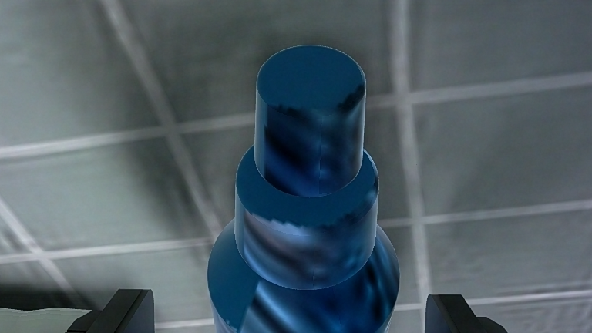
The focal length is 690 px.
Aiming the tool tip at the surface at 465,173 without moving forward requires 0.039 m to the right and 0.035 m up.
The fingertips would draw even with the surface at 29,289 after a forward move of 0.040 m.
Measured sideways from the fingers, the position of the surface at 29,289 is 0.072 m to the left.
The lateral move that lines the hand up with the surface at 186,307 is 0.030 m to the left.
Moving straight along its axis, the tool tip reaches the level of the surface at 465,173 after 0.006 m.
